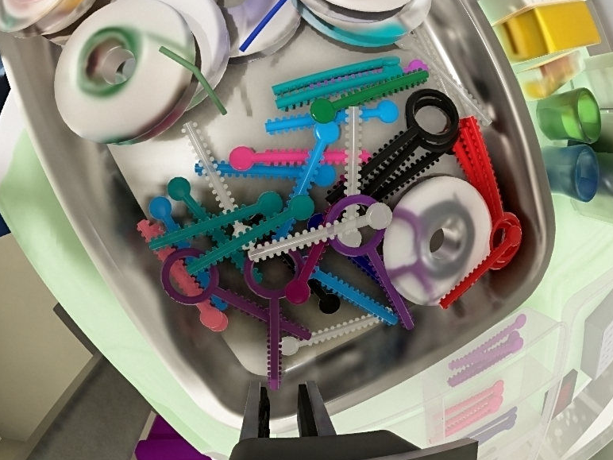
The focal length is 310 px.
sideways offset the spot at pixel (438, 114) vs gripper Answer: Close to 0.077 meters to the right.
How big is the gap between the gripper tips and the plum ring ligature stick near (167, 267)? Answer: That's about 0.077 meters.
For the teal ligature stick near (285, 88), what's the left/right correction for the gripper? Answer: 0.001 meters to the right, more or less.
